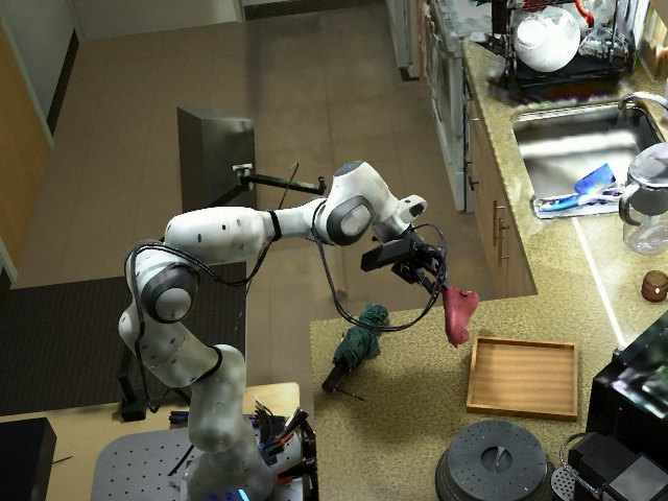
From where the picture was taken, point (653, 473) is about 5.7 ft away.
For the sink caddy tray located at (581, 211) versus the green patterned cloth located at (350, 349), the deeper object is the sink caddy tray.
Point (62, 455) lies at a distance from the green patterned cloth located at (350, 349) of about 2.6 ft.
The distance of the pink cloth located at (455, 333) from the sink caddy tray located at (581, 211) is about 2.4 ft.
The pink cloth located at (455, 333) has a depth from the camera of 7.0 ft.
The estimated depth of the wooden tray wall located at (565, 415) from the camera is 6.9 ft.
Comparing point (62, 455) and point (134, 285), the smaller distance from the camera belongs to point (134, 285).
